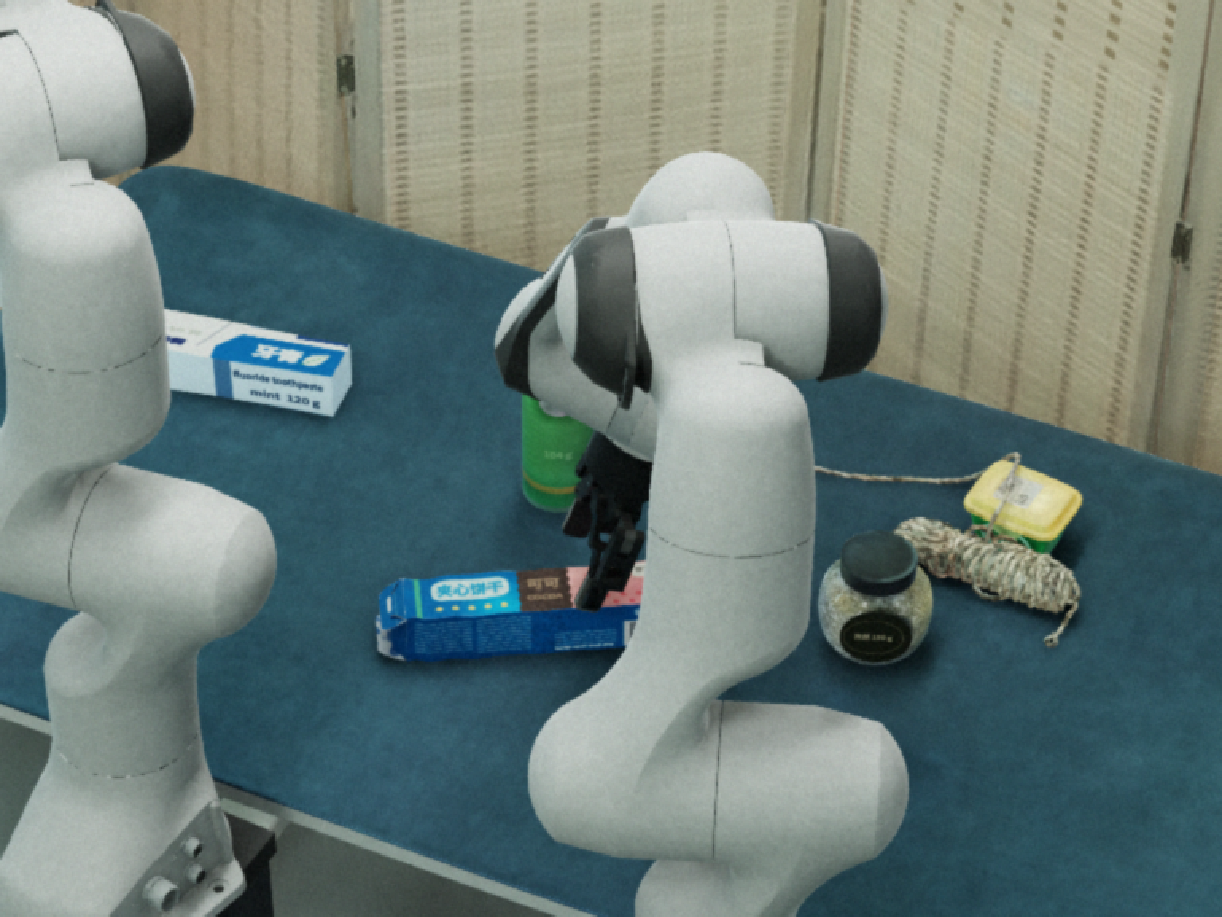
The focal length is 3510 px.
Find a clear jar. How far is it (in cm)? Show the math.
Location: (877, 642)
Endpoints: (818, 608), (930, 619)
Size in pixels = √((930 - 818)² + (619 - 608)²) = 113 px
Real size ≈ 9.5 cm
Distance from the camera = focal length × real size / size in pixels = 3510 × 9.5 / 113 = 295.1 cm
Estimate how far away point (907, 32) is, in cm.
340.9
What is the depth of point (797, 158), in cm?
360.0
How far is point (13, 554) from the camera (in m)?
2.49
